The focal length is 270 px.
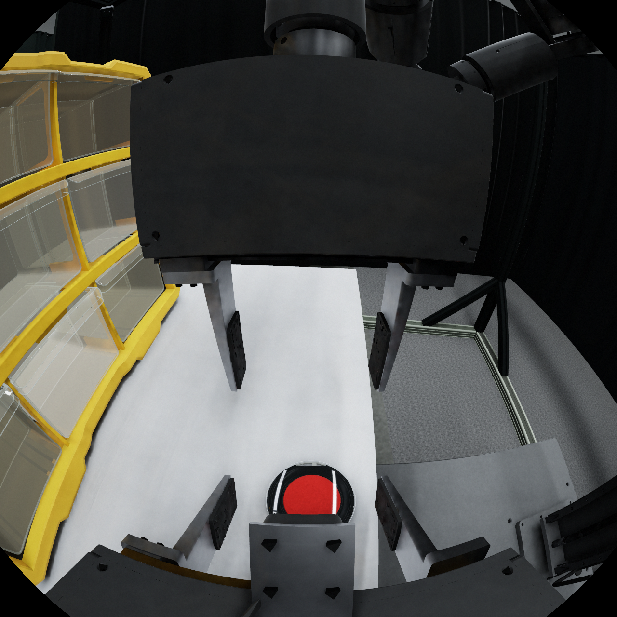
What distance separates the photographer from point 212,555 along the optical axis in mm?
87

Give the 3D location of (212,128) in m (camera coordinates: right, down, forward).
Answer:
(-0.036, -0.068, 0.082)

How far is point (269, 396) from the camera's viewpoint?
9.11 inches

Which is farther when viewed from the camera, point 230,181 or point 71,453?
point 71,453

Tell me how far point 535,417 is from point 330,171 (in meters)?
1.337

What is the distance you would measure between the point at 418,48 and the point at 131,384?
1.443 feet

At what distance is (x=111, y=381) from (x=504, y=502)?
0.710 m

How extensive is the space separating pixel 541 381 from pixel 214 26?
2537 mm

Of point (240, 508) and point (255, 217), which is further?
point (240, 508)

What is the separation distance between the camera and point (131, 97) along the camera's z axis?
70mm

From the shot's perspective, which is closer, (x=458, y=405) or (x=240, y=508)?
(x=240, y=508)

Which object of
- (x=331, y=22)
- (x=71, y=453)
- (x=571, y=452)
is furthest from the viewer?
(x=571, y=452)

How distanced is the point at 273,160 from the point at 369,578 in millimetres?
234

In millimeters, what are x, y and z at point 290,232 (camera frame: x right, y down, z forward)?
(-7, -30, 103)

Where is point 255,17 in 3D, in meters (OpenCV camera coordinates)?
(-0.273, -1.494, 0.766)

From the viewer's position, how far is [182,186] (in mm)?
92

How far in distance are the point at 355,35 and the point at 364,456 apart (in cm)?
26.9

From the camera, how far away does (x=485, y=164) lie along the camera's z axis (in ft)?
0.286

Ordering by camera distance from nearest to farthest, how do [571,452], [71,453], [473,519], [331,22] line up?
[331,22], [71,453], [473,519], [571,452]

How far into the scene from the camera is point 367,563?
4.54 inches

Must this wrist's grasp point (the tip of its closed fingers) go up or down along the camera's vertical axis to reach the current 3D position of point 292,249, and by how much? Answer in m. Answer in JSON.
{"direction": "up", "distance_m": 0.139}

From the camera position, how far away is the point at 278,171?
0.091 meters

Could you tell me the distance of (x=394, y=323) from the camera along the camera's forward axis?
0.135m

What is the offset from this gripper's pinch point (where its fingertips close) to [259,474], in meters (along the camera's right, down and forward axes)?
(-0.035, 0.009, 0.035)

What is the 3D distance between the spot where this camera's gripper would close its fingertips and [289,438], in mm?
64

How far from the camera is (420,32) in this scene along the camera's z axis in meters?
0.127

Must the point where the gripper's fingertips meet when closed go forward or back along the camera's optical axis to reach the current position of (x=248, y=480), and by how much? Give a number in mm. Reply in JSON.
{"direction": "forward", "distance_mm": 30}
